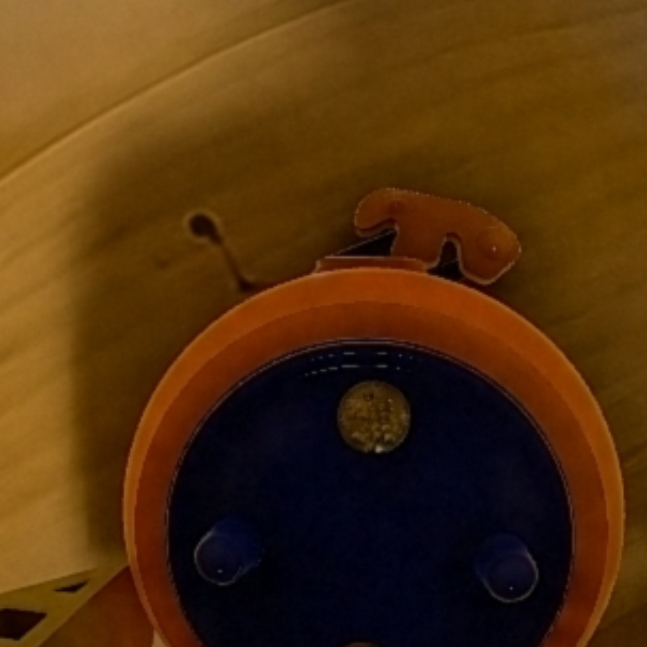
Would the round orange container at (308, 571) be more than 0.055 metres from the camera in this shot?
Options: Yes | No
Yes
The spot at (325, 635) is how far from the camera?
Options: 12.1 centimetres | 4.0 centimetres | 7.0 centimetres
7.0 centimetres
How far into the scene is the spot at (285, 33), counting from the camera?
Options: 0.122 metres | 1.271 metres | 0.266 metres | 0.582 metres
0.122 metres
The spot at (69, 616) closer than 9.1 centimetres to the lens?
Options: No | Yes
Yes
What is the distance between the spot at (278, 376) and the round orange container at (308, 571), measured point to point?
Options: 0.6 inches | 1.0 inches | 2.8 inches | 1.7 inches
1.0 inches
